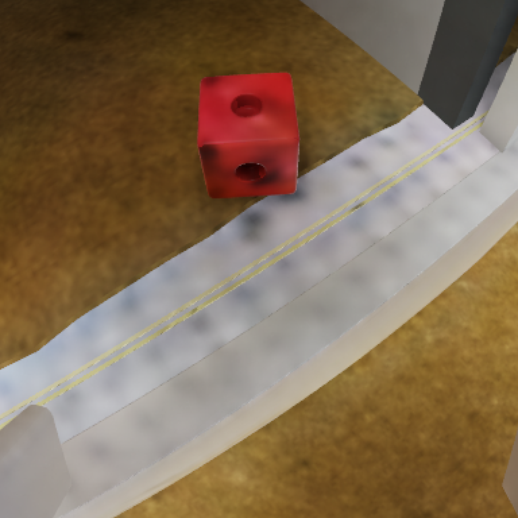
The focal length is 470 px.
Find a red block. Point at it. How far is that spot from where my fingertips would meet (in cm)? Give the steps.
Where the fingertips would meet: at (285, 465), depth ≈ 6.7 cm
Red block: at (252, 136), depth ≈ 15.2 cm
Forward = object depth − fingertip depth = 15.2 − 6.7 = 8.5 cm
Right of the fingertips ≈ -1.2 cm
Down from the fingertips ≈ -6.4 cm
Distance = √(forward² + right² + down²) = √(8.5² + (-1.2)² + (-6.4)²) = 10.7 cm
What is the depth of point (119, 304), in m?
0.157
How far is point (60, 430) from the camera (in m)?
0.131
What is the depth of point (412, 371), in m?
0.375
